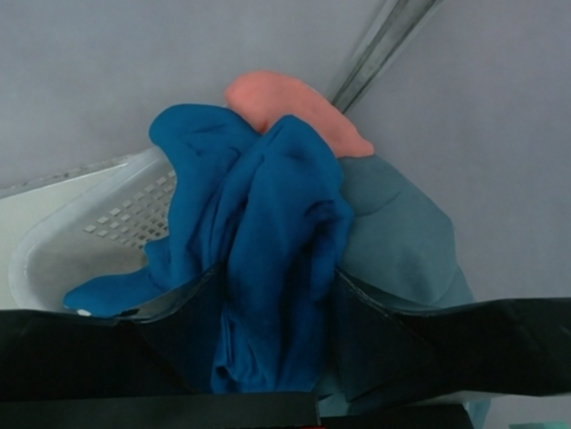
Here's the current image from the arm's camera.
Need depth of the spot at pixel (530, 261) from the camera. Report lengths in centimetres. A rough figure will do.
21
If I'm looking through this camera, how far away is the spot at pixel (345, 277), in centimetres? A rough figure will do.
11
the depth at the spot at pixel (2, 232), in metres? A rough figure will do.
0.23
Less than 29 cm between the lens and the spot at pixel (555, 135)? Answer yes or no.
Yes
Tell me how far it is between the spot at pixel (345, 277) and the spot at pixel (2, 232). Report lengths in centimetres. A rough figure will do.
34
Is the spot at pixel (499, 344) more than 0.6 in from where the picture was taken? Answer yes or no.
Yes
